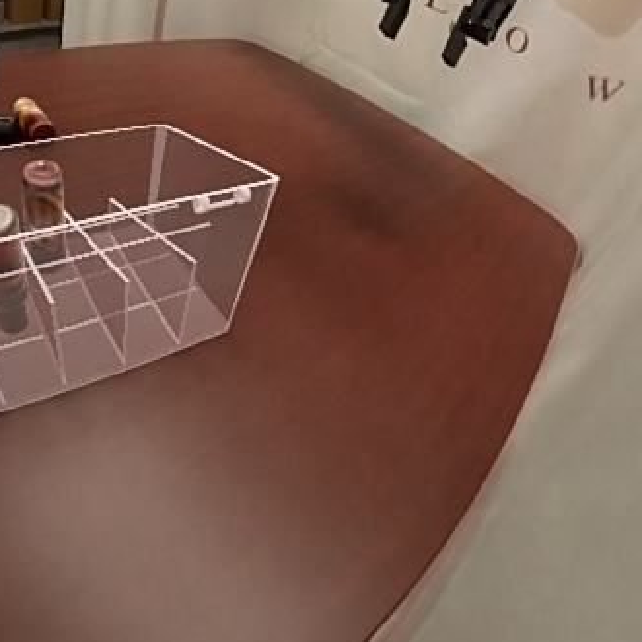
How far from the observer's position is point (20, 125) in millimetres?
252

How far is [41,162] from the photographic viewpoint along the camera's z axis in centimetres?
16.2

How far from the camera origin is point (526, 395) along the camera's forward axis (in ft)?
0.862

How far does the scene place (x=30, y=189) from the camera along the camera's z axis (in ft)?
0.510

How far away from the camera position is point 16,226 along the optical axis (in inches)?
5.21

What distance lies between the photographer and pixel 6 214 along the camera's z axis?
128 millimetres

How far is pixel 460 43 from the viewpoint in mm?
211

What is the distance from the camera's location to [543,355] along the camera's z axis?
11.63 inches
